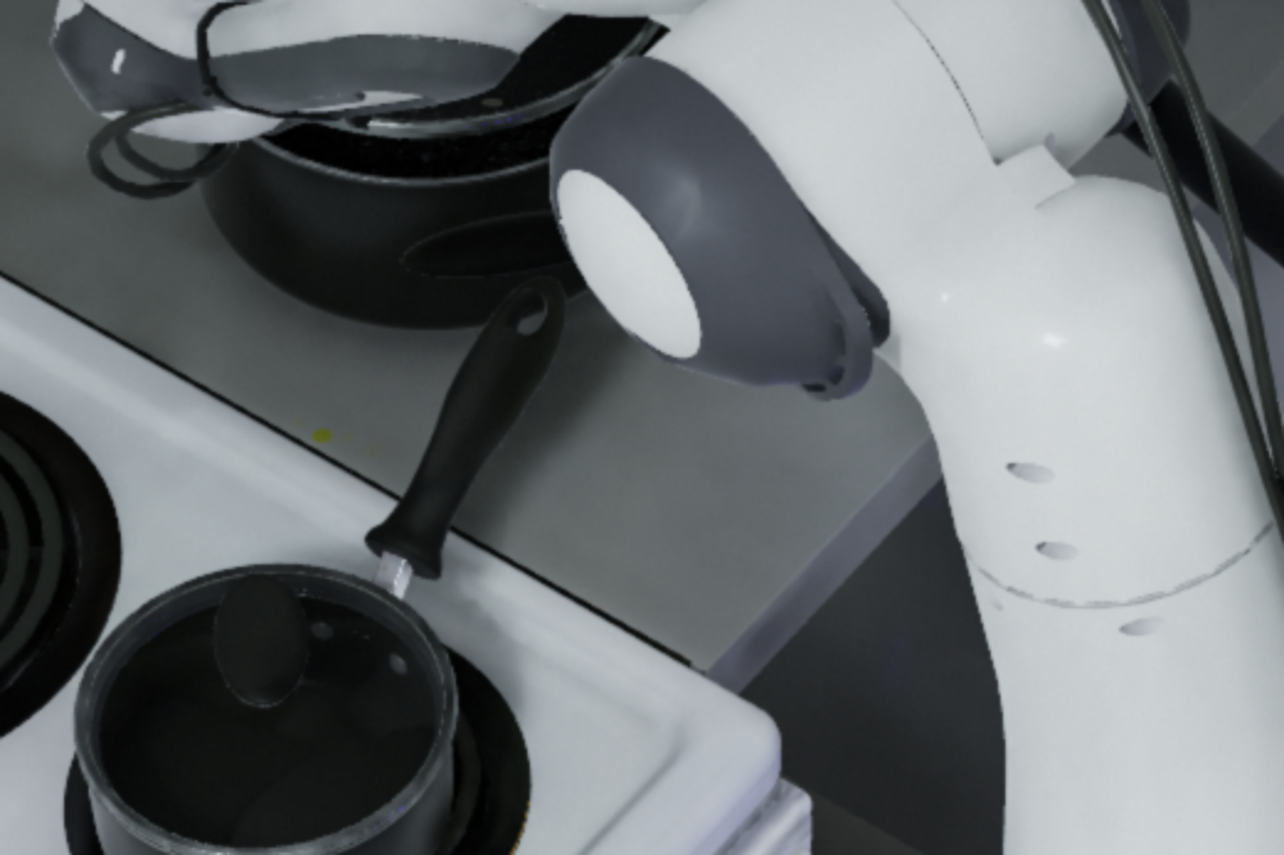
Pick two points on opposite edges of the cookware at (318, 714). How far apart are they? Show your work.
Physical size ≈ 15.0 cm
Opposite edges: (73, 714), (455, 714)
Size in the image = 455 − 73 = 382 px
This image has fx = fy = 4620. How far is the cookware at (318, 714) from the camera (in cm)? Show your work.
Depth = focal length × physical size ÷ size in the image = 4620 × 15.0 ÷ 382 = 181.4 cm
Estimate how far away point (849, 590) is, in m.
2.893
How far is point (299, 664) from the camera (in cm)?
179.4
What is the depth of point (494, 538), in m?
2.000
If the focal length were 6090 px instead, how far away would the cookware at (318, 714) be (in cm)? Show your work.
Depth = focal length × physical size ÷ size in the image = 6090 × 15.0 ÷ 382 = 239.1 cm
